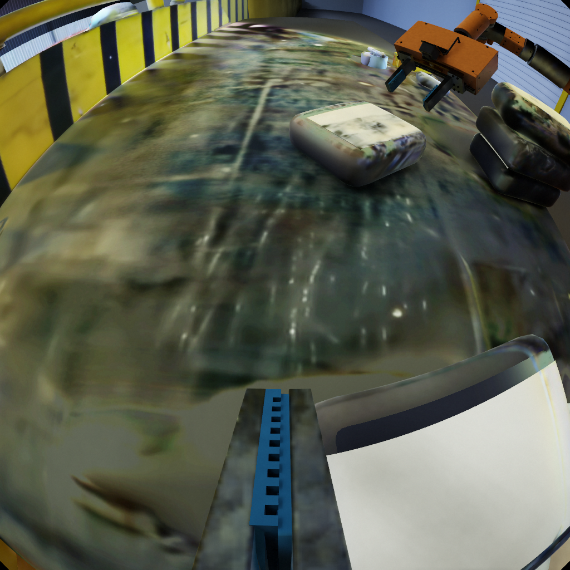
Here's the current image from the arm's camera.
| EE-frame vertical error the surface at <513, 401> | 21 mm down |
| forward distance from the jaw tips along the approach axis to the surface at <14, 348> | 135 mm |
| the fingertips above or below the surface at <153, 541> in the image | above |
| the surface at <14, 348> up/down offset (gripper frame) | 62 mm down |
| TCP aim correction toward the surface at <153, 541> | 105 mm left; 178 mm down |
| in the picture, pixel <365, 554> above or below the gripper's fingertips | below |
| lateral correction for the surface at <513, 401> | 113 mm right |
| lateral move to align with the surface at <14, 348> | 331 mm left |
